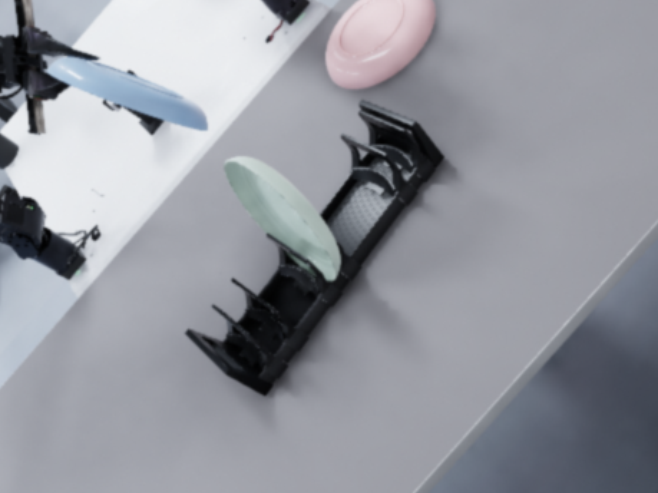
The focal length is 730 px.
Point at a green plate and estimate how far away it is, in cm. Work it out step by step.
Location: (294, 228)
Endpoints: (229, 159), (339, 269)
Apparent size = √((339 - 229)² + (269 - 159)²) = 156 px
Real size ≈ 19.7 cm
Distance = focal length · real size / apparent size = 730 · 19.7 / 156 = 92.2 cm
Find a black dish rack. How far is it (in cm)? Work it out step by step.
Location: (382, 175)
Endpoints: (221, 369), (411, 119)
Apparent size = √((411 - 221)² + (369 - 119)²) = 314 px
Real size ≈ 41.1 cm
Distance = focal length · real size / apparent size = 730 · 41.1 / 314 = 95.6 cm
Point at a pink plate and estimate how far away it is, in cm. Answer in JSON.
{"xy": [353, 43], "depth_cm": 113.7}
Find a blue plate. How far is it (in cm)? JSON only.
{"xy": [122, 92], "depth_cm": 83.7}
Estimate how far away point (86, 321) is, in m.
1.240
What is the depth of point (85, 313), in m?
1.253
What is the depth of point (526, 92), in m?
0.951
